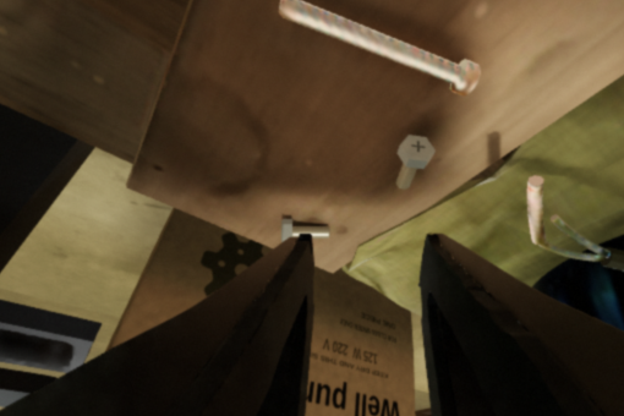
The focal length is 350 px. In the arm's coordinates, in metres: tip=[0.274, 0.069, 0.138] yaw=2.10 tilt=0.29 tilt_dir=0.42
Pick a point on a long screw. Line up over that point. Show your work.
Long screw: at (388, 48)
Going straight down, the gripper lands at: (369, 136)
Error right in the image ≈ 0.003 m
Error up in the image ≈ 0.029 m
Image right, in the arm's axes = (cos(yaw), sin(yaw)) = (cos(2.10), sin(2.10)) = (-0.505, 0.863)
Image up, in the arm's axes = (-sin(yaw), cos(yaw)) = (-0.863, -0.505)
Move = error right × image right + error up × image up = 0.003 × (-0.505, 0.863) + 0.029 × (-0.863, -0.505) = (-0.027, -0.012) m
New position = tip + move = (0.274, 0.069) + (-0.027, -0.012) = (0.247, 0.057) m
Distance to move = √((-0.027)² + (-0.012)²) = 0.030 m
Lined up already (within 0.02 m)? 0.030 ≥ 0.02, so no
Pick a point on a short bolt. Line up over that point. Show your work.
Short bolt: at (414, 148)
Going straight down, the gripper lands at: (369, 136)
Error right in the image ≈ 0.013 m
Error up in the image ≈ 0.002 m
Image right, in the arm's axes = (cos(yaw), sin(yaw)) = (cos(2.10), sin(2.10)) = (-0.505, 0.863)
Image up, in the arm's axes = (-sin(yaw), cos(yaw)) = (-0.863, -0.505)
Move = error right × image right + error up × image up = 0.013 × (-0.505, 0.863) + 0.002 × (-0.863, -0.505) = (-0.008, 0.010) m
New position = tip + move = (0.274, 0.069) + (-0.008, 0.010) = (0.266, 0.079) m
Distance to move = √((-0.008)² + 0.010²) = 0.013 m
Lined up already (within 0.02 m)? 0.013 < 0.02, so yes
